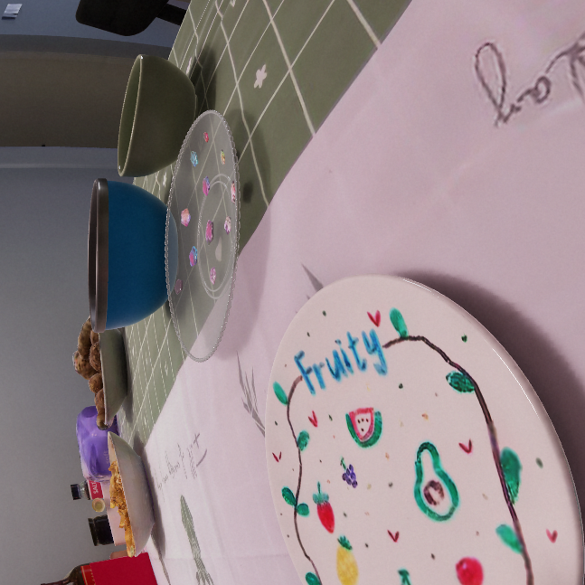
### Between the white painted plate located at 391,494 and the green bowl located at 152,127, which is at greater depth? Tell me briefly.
Looks like the green bowl.

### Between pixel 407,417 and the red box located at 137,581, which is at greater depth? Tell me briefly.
Looks like the red box located at 137,581.

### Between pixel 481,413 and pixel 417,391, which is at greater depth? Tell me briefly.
Looks like pixel 417,391.

